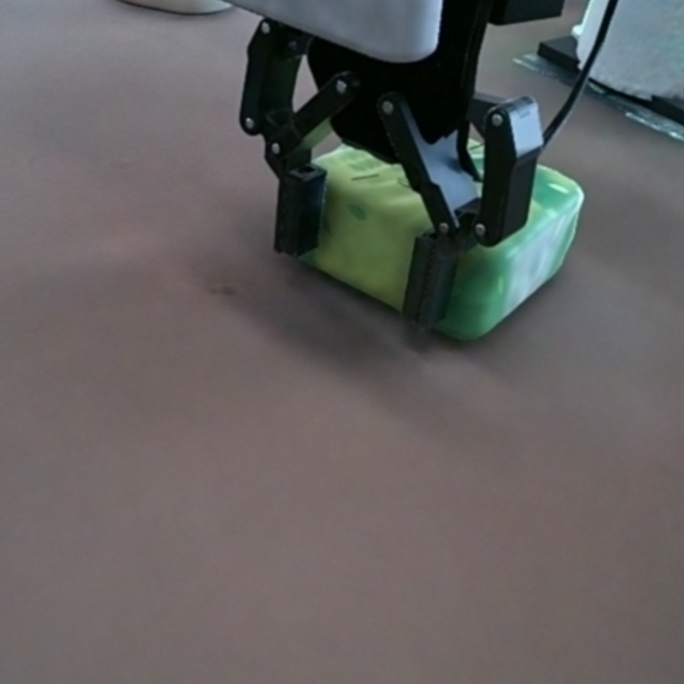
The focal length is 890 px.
### Pixel (313, 375) — depth? [cm] Round it.
43 cm.

### Say how far pixel (36, 319) is from pixel (303, 326). [cm] Round it.
13 cm.

### Which lies at the greater depth: pixel (245, 557) or pixel (336, 422)?
Pixel (336, 422).

